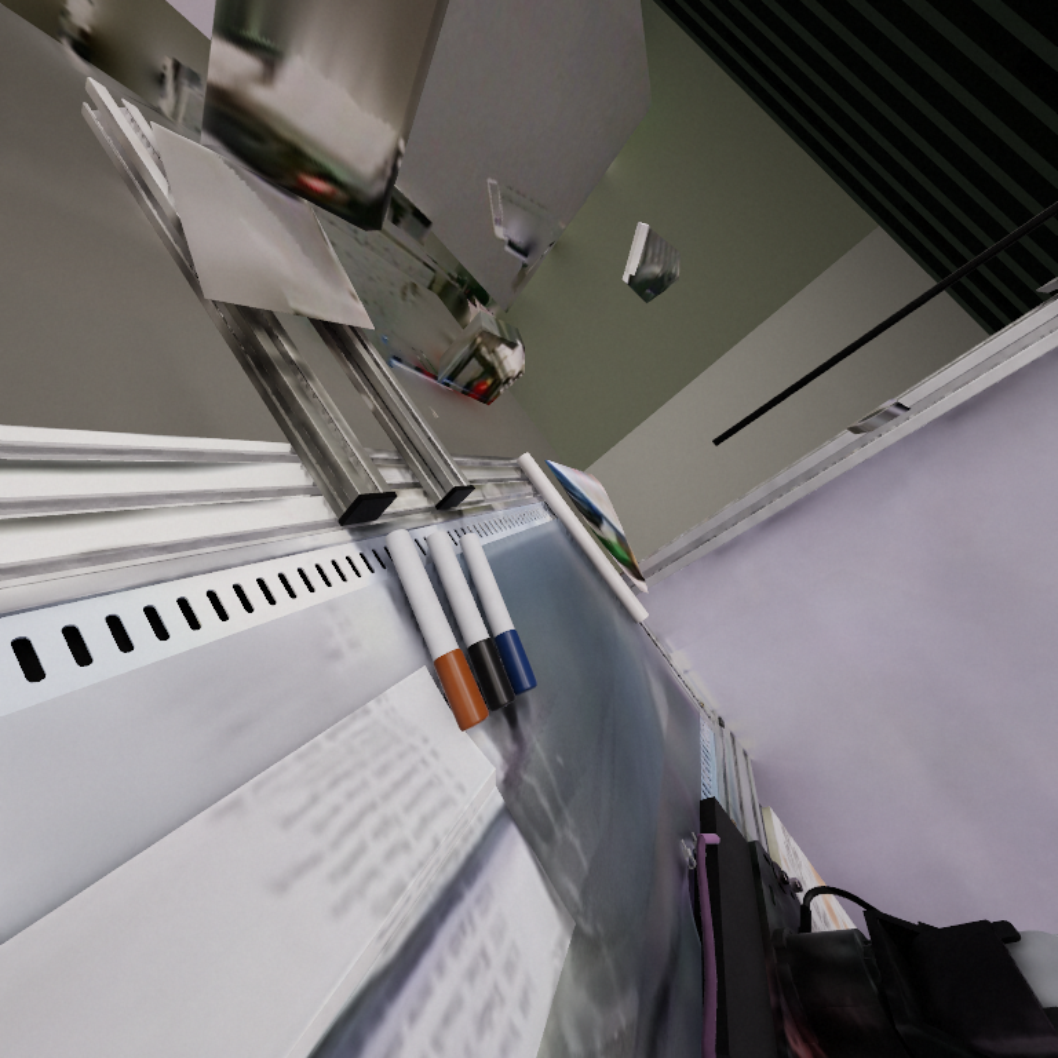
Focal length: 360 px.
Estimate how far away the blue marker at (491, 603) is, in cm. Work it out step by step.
Physical span ≈ 14.1 cm
Edges: (464, 534), (527, 691)
Span in pixels = √((527 − 464)² + (691 − 534)²) = 169 px
Distance = focal length × physical span ÷ span in pixels = 360 × 14.1 ÷ 169 = 30.0 cm
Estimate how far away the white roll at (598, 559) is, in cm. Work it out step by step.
Physical span ≈ 30.6 cm
Edges: (521, 456), (643, 620)
Span in pixels = √((643 − 521)² + (620 − 456)²) = 204 px
Distance = focal length × physical span ÷ span in pixels = 360 × 30.6 ÷ 204 = 54.0 cm
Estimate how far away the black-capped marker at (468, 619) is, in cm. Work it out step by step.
Physical span ≈ 13.9 cm
Edges: (434, 533), (503, 706)
Span in pixels = √((503 − 434)² + (706 − 533)²) = 186 px
Distance = focal length × physical span ÷ span in pixels = 360 × 13.9 ÷ 186 = 26.9 cm
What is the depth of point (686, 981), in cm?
23.2
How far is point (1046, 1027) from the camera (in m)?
0.19
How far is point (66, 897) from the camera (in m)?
0.10
